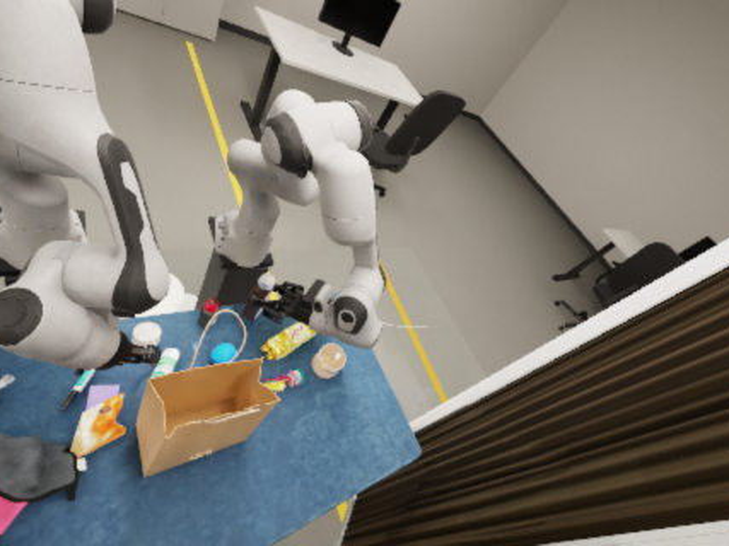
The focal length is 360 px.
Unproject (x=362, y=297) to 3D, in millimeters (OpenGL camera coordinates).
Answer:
(-8, -57, -838)

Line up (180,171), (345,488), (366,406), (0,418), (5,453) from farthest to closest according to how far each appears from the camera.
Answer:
(180,171)
(366,406)
(345,488)
(0,418)
(5,453)

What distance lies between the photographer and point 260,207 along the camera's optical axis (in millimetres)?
1018

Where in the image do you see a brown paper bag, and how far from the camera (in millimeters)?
(169, 412), 809 millimeters

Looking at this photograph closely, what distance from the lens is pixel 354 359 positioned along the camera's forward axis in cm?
117.6

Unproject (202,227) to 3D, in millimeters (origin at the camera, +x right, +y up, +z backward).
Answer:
(-958, 266, -2106)

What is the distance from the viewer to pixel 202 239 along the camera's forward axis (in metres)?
2.055

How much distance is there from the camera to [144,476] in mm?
739

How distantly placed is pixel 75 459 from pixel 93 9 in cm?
76.3

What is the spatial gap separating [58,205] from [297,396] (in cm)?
71.6

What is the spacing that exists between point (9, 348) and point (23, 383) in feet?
1.342

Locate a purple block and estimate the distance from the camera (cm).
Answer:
[103,391], 75.4 cm

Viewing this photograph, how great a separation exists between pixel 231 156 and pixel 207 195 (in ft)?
4.994

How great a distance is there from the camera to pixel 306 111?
0.649m

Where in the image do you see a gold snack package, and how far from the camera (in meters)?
(274, 345), 1.005 meters

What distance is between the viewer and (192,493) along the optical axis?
2.511 ft

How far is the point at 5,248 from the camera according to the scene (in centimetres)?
81.7

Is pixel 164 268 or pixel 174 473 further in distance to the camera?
pixel 174 473

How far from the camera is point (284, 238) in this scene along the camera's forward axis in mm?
2381

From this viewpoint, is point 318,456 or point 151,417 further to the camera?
point 318,456
